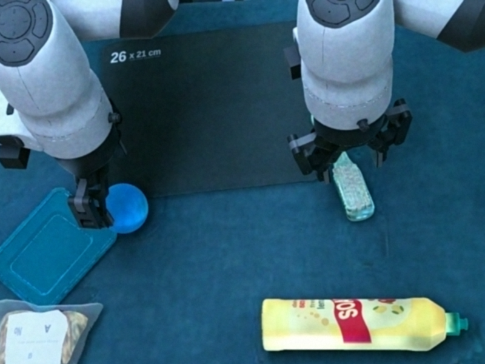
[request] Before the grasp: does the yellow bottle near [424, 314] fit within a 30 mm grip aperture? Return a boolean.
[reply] false
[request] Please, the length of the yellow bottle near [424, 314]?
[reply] around 201 mm
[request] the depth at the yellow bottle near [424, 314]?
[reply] around 971 mm
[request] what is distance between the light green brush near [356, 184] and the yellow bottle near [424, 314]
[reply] around 195 mm
